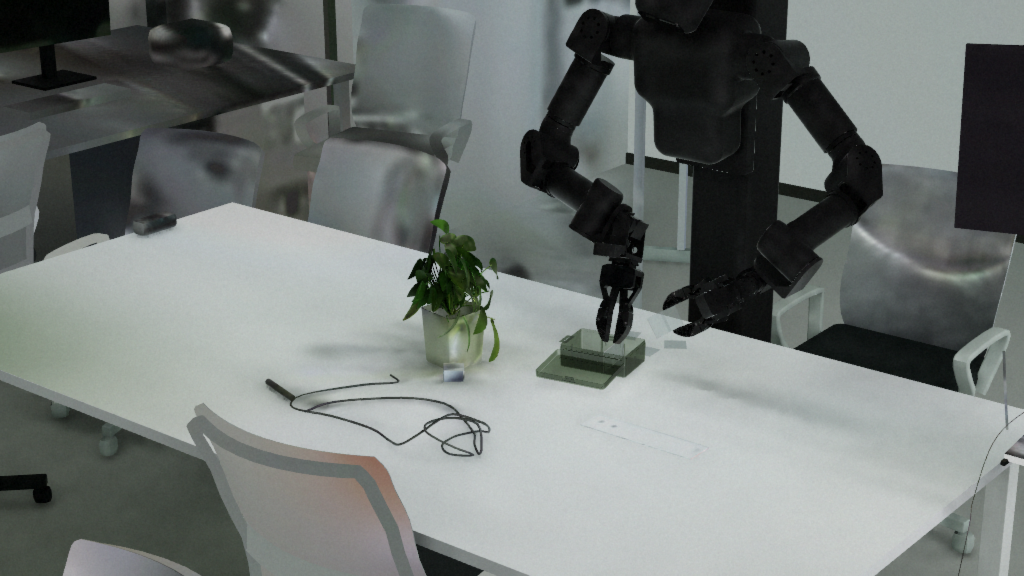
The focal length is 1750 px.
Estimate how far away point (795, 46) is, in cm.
370.1
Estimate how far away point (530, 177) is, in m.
3.949
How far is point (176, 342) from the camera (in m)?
3.972
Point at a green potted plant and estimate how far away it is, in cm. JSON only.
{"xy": [451, 322], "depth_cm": 375.1}
